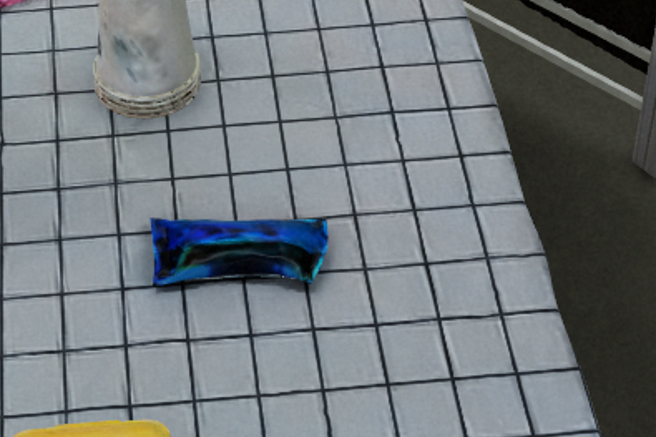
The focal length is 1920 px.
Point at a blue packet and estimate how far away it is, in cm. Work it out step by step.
Position in the image: (303, 236)
Edges: (154, 252), (326, 248)
Apparent span = sqrt((326 - 154)**2 + (252 - 248)**2) = 172 px
Actual span ~ 10.7 cm
Distance = focal length * actual span / apparent span = 1920 * 10.7 / 172 = 119.4 cm
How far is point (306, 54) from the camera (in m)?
1.344
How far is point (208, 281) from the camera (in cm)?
119.2
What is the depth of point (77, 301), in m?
1.187
